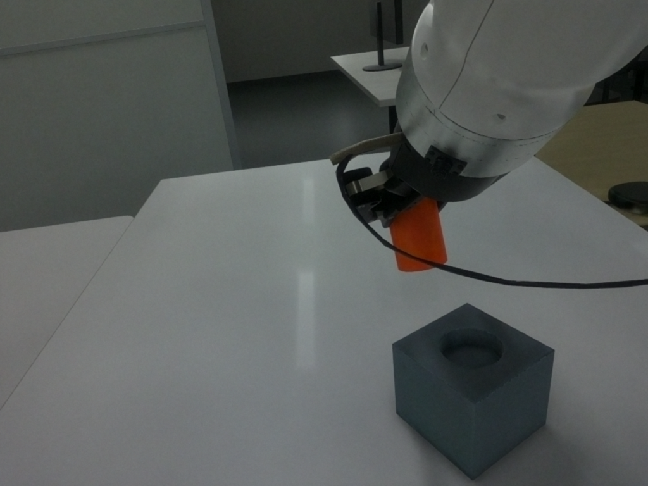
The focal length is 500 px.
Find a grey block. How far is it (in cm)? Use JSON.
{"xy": [485, 397], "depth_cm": 35.3}
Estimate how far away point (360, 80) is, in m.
2.24
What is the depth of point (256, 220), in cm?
87.9
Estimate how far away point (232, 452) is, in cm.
43.2
